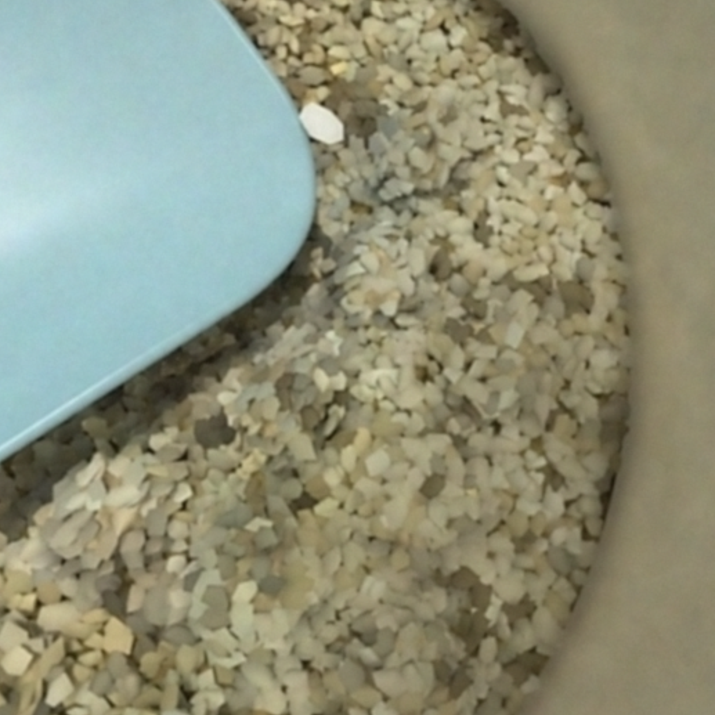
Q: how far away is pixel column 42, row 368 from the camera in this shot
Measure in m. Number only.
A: 0.077
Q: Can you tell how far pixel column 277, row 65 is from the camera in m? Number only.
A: 0.098
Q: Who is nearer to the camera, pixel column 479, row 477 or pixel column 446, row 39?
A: pixel column 479, row 477
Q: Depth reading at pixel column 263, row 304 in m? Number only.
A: 0.101
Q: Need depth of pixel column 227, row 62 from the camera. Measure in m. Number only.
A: 0.094
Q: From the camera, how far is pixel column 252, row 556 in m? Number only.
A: 0.069
